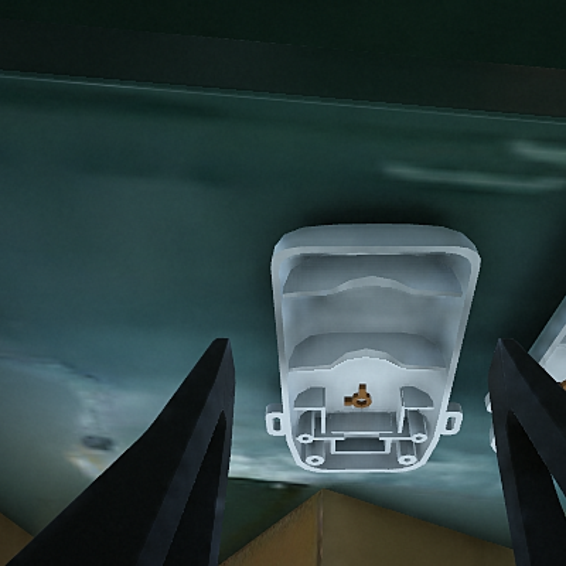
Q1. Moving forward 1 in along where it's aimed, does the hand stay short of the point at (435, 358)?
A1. no

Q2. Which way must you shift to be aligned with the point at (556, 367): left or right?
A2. right

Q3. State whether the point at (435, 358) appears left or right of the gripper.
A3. right

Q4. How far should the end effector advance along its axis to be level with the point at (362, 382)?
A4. 0.7 in

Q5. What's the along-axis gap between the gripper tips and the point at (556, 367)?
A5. 0.7 in

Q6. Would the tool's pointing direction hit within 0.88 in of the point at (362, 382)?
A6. no

